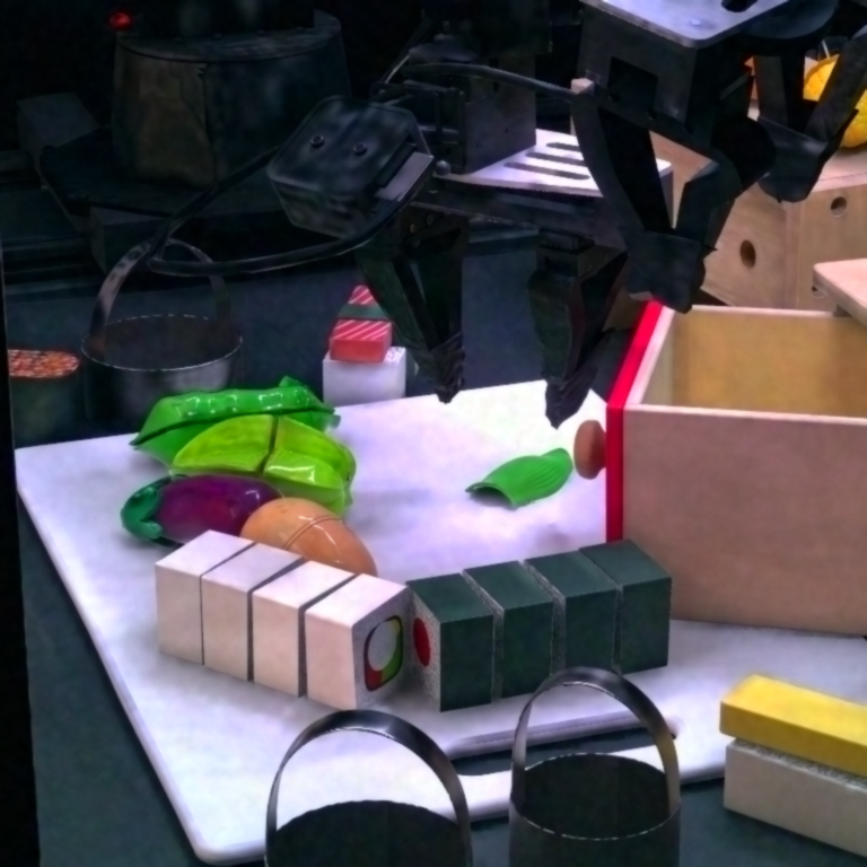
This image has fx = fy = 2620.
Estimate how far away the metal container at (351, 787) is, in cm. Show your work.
Real size ~ 6.0 cm
Edge pixels: (270, 787), (462, 787)
Apparent size = 462 - 270 = 192 px
Distance = focal length * real size / apparent size = 2620 * 6.0 / 192 = 81.9 cm
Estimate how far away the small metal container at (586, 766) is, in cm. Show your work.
Real size ~ 5.4 cm
Edge pixels: (511, 766), (678, 766)
Apparent size = 678 - 511 = 167 px
Distance = focal length * real size / apparent size = 2620 * 5.4 / 167 = 84.7 cm
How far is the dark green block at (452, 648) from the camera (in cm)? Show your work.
Real size ~ 5.0 cm
Edge pixels: (448, 574), (457, 708)
Apparent size = sqrt((457 - 448)**2 + (708 - 574)**2) = 134 px
Distance = focal length * real size / apparent size = 2620 * 5.0 / 134 = 97.8 cm
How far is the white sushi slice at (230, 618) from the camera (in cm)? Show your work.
Real size ~ 5.0 cm
Edge pixels: (209, 668), (263, 544)
Apparent size = sqrt((263 - 209)**2 + (668 - 544)**2) = 135 px
Distance = focal length * real size / apparent size = 2620 * 5.0 / 135 = 97.0 cm
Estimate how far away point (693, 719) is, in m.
0.93
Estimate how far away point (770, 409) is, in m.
1.08
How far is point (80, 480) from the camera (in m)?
1.14
